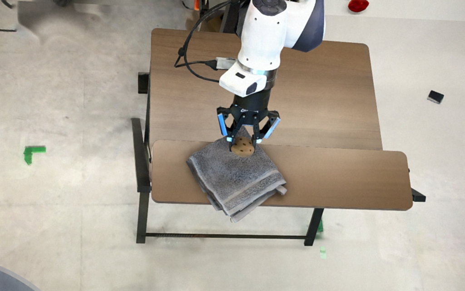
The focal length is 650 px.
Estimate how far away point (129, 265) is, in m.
2.230
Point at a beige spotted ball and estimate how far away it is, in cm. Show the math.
Pixel: (241, 142)
Edges: (234, 143), (253, 152)
Size in pixels = sqrt((253 - 234)^2 + (152 - 143)^2) = 21 px
Real size ≈ 4.7 cm
Distance = focal length * real size / size in pixels = 650 * 4.7 / 21 = 145.5 cm
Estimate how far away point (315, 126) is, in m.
1.760
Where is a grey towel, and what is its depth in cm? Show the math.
Pixel: (233, 187)
Edges: (216, 139), (256, 207)
Size in pixels = sqrt((256 - 216)^2 + (207 - 139)^2) = 79 px
Real size ≈ 18.1 cm
Distance = focal length * real size / size in pixels = 650 * 18.1 / 79 = 148.9 cm
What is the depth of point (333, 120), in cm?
177.7
